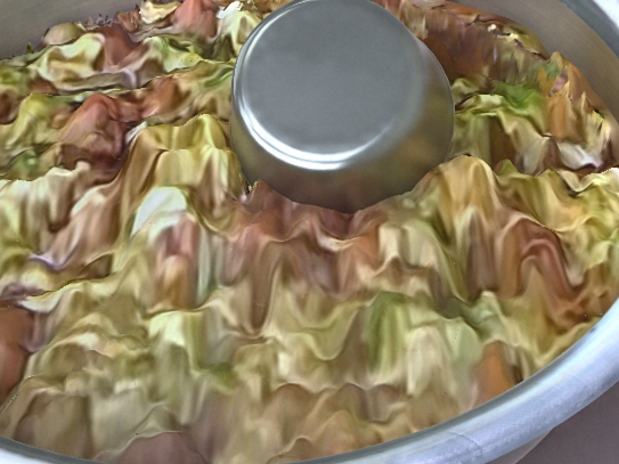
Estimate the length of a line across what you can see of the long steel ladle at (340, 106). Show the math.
Actual size ~ 13.3 cm
Edge pixels: (230, 106), (454, 106)
Size in pixels = 454 - 230 = 224 px
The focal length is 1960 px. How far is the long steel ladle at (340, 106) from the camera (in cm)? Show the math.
Depth = focal length * actual size / size in pixels = 1960 * 13.3 / 224 = 116.4 cm
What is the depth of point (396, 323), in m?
1.057
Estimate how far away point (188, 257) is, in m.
1.087
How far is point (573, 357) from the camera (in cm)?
97.6
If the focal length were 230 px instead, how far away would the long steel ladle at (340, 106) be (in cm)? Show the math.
Depth = focal length * actual size / size in pixels = 230 * 13.3 / 224 = 13.7 cm
